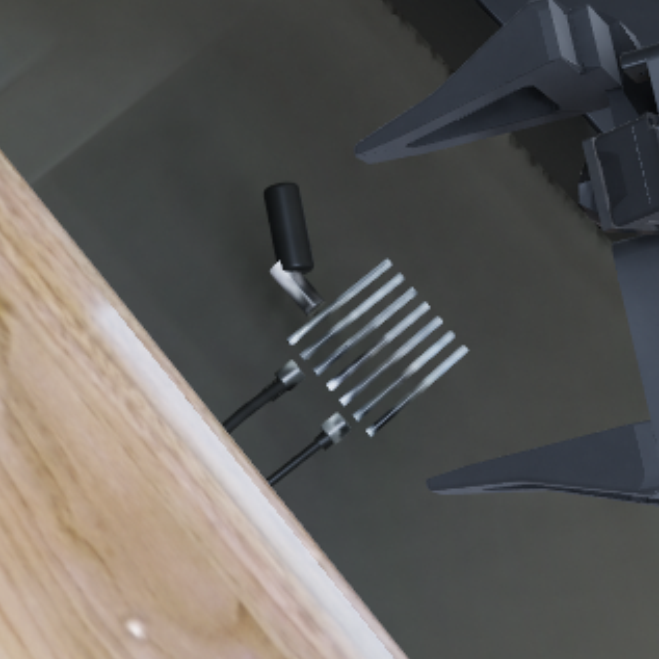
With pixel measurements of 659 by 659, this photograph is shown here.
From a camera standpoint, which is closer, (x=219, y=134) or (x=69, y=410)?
(x=69, y=410)

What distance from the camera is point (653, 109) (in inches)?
36.14

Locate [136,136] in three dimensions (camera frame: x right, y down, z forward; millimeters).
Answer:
(-123, -123, 1962)

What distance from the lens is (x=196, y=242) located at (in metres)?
1.95

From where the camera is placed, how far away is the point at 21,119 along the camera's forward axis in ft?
6.46

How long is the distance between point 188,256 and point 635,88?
3.421 feet

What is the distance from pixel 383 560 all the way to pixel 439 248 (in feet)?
0.65

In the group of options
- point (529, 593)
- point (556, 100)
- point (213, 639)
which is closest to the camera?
point (556, 100)

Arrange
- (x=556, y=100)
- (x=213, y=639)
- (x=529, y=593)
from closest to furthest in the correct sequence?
1. (x=556, y=100)
2. (x=213, y=639)
3. (x=529, y=593)

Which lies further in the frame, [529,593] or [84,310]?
[529,593]

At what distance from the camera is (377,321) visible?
1563 millimetres

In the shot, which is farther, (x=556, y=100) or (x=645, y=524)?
(x=645, y=524)

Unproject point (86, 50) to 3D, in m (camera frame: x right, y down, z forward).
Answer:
(-0.156, -0.178, 1.975)

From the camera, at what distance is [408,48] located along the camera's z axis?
77.25 inches

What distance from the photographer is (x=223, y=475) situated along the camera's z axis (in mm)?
1033

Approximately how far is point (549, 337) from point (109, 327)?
0.90 meters

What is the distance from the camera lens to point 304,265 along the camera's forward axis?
157.9 centimetres

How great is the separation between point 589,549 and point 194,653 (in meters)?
0.90

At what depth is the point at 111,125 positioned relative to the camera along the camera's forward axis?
6.446 ft

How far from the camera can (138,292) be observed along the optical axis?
1943 millimetres

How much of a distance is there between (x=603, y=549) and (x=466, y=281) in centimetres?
18.8

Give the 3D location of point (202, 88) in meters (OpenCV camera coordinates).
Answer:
(-0.081, -0.154, 1.966)

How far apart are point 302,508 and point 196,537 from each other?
34.71 inches
